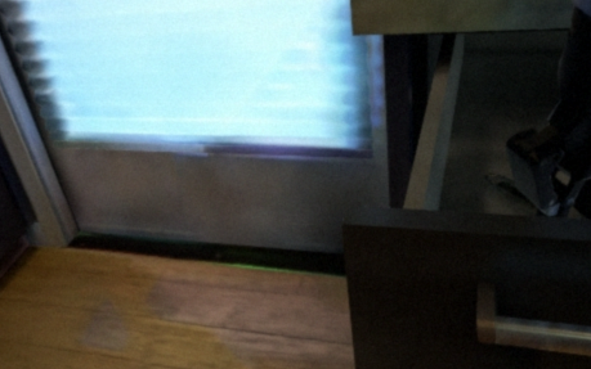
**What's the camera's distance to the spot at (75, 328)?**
5.1 ft

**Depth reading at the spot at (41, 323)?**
5.2 ft

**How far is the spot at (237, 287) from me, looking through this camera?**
5.3 ft

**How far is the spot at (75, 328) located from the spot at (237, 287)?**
1.4 ft

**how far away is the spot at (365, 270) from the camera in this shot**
1.2 ft

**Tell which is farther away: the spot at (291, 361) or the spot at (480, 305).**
The spot at (291, 361)

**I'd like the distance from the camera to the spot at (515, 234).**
1.0 ft

